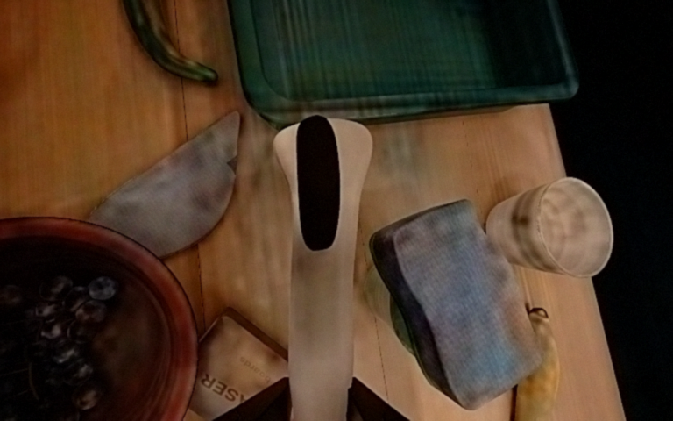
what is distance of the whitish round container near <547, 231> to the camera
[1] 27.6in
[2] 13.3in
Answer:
2
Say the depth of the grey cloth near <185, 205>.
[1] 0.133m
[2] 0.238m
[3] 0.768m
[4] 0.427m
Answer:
2
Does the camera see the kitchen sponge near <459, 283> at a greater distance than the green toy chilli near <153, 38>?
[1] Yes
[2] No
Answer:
2
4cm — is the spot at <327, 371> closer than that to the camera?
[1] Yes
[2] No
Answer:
2
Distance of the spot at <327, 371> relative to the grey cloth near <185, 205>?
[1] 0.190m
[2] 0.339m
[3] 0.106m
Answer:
1
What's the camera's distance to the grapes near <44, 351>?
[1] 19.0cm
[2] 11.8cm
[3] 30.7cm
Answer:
1
